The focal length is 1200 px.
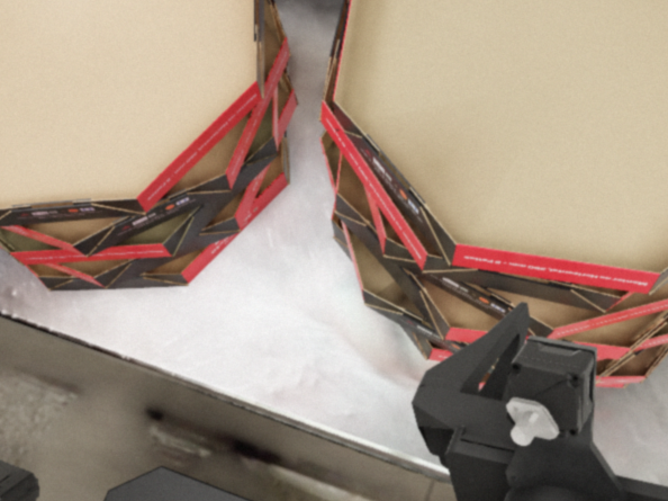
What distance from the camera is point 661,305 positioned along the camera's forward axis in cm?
93.2

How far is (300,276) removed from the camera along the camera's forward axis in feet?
3.991

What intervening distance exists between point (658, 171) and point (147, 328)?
553mm

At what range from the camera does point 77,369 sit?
2139 mm

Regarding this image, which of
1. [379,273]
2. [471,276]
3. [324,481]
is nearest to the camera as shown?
[471,276]

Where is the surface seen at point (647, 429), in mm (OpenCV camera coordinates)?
(298, 170, 1131)

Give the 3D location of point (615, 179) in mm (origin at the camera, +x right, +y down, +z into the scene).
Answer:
(214, -54, 904)

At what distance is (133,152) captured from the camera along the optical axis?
3.498 feet

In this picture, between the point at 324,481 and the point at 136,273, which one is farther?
the point at 324,481

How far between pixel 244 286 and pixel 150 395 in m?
0.944

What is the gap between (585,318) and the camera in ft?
3.123

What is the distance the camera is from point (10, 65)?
1.109 m

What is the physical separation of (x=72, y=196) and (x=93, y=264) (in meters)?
0.149

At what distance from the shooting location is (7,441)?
2113 millimetres

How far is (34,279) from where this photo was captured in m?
1.248

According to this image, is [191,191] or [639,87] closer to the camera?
[639,87]

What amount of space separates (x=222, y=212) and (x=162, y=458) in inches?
38.46

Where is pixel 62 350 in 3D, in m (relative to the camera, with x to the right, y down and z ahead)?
(-0.484, 0.178, 2.153)

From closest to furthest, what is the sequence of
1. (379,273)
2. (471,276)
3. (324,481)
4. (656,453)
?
(471,276)
(379,273)
(656,453)
(324,481)

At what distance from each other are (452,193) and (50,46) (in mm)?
435

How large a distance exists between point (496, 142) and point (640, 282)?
0.157m

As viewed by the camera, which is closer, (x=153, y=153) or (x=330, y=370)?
(x=153, y=153)

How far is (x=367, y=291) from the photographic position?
39.61 inches
